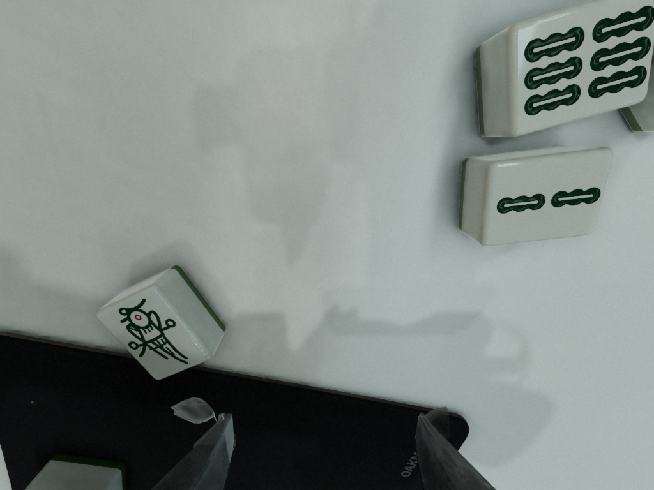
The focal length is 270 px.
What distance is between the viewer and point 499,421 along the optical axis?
0.177m

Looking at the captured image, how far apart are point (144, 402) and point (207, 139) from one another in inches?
6.13

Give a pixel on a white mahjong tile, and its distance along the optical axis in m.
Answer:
(542,61), 0.085 m

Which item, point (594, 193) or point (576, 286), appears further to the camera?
point (576, 286)

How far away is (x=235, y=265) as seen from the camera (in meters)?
0.134

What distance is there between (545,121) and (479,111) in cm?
2.4

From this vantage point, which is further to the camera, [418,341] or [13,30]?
[418,341]

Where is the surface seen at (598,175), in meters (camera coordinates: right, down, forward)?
(0.097, -0.025, 0.098)

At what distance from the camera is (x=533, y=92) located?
0.290 ft

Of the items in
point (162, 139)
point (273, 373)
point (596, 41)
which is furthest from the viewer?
point (273, 373)

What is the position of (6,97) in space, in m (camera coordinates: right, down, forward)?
(-0.125, -0.057, 0.107)

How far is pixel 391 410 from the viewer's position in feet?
0.545

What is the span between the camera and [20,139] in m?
0.112

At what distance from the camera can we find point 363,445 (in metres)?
0.177

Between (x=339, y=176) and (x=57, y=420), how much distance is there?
222 mm

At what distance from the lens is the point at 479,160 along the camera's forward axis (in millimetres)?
105

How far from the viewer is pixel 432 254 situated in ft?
0.437

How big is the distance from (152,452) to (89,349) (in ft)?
0.278
